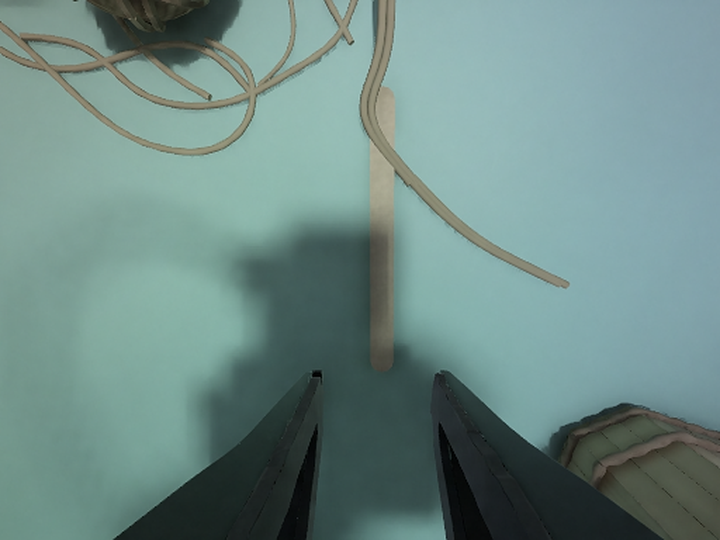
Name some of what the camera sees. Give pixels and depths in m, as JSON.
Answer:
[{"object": "popsicle stick", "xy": [378, 329], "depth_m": 0.135}]

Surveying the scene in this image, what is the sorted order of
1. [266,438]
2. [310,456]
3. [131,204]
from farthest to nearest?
1. [131,204]
2. [310,456]
3. [266,438]

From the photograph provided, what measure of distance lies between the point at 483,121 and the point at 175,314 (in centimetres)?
15.1

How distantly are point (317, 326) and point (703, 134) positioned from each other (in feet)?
0.555

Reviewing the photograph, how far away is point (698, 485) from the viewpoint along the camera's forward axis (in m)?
0.097

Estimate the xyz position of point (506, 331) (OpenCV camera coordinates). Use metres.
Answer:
(0.061, 0.026, 0.135)

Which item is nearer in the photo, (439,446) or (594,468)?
(439,446)

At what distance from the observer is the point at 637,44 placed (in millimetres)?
122

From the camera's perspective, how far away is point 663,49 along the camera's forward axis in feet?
0.399

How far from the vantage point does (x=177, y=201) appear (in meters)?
0.136

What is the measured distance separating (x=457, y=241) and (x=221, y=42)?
4.86 inches

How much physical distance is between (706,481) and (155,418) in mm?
203

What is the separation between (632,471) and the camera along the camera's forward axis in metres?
0.110

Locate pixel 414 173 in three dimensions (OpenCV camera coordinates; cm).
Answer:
(2.2, -3.9, 13.0)

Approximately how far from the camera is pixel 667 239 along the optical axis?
12.9 cm

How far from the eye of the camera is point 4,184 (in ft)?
0.455

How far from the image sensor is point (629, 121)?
0.409 feet

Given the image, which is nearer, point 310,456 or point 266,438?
point 266,438
